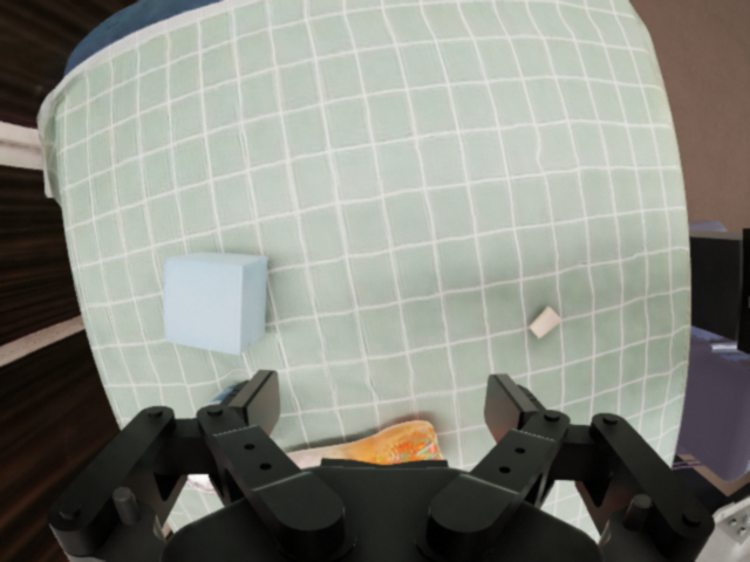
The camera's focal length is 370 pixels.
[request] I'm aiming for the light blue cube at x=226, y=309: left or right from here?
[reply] Left
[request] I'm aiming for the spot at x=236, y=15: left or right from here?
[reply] Left
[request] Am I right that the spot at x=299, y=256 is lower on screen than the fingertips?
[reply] No
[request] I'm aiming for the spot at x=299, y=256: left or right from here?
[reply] Left
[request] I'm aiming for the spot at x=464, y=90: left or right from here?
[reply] Right
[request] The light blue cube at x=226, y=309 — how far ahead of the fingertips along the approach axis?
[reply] 0.111 m
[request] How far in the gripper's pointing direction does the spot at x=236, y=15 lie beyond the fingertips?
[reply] 0.178 m
